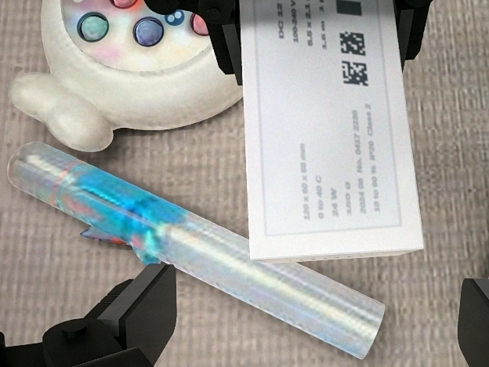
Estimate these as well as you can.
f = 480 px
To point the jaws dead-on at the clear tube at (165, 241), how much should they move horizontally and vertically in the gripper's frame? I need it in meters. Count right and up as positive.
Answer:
[-0.112, -0.051]
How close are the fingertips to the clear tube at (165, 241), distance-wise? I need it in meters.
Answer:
0.226
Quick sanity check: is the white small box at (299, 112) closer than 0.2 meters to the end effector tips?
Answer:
yes
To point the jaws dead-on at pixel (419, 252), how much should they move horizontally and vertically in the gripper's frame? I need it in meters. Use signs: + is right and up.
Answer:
[0.079, -0.070]
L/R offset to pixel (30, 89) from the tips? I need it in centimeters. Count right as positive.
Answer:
-22.2
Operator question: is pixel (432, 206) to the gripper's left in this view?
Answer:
no
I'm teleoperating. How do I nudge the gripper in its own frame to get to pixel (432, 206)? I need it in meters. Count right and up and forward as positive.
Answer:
[0.090, -0.036, 0.242]
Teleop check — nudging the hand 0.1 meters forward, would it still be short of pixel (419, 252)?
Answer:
yes
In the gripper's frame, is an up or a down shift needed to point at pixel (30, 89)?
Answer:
up
